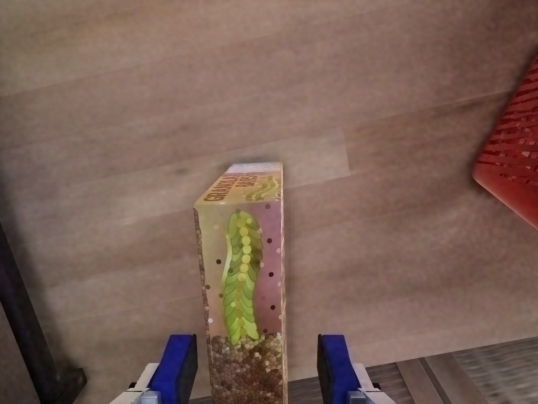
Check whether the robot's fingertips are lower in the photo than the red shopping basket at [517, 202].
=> Yes.
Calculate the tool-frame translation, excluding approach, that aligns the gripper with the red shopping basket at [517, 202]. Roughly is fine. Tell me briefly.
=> Shift it 5 inches to the right and 3 inches up.
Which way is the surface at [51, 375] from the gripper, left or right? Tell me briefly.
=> Easy: left.
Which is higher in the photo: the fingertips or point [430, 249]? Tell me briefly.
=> Point [430, 249] is higher in the photo.
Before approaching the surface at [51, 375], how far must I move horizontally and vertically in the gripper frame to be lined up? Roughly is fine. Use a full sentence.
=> Move the gripper 6 inches to the left and 3 inches down.
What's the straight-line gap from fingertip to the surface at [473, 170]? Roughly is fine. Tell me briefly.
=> About 8 inches.
